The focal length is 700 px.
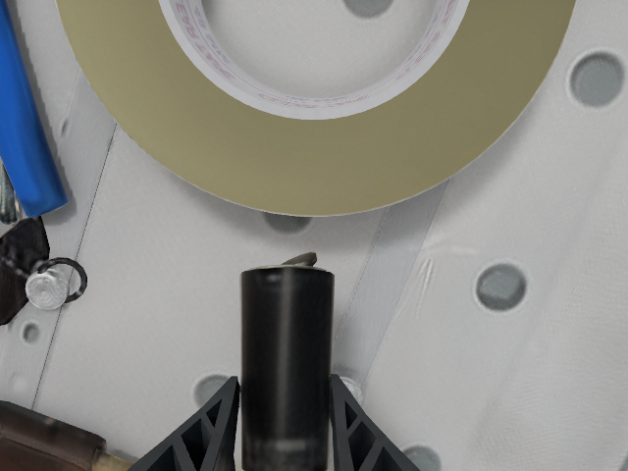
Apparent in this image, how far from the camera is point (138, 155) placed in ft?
0.780

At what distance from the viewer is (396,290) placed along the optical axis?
246 millimetres

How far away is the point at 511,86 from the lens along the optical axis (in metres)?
0.180

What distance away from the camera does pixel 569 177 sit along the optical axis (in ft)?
0.770

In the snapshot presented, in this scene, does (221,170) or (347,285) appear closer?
(221,170)

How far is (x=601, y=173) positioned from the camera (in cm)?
23.4

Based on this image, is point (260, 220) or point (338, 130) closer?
point (338, 130)

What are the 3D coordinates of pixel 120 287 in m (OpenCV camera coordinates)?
(-0.069, 0.019, 0.250)

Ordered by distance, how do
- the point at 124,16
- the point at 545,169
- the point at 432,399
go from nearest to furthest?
1. the point at 124,16
2. the point at 545,169
3. the point at 432,399

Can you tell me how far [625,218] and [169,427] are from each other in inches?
6.99

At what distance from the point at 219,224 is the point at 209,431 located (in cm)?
12.0

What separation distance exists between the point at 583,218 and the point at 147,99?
0.148 meters

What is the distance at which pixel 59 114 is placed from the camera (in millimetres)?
235

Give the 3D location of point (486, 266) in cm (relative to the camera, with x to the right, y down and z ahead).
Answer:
(6.0, 1.1, 24.3)

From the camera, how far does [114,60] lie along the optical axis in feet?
0.596

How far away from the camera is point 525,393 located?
251 mm

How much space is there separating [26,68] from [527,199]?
17.2cm
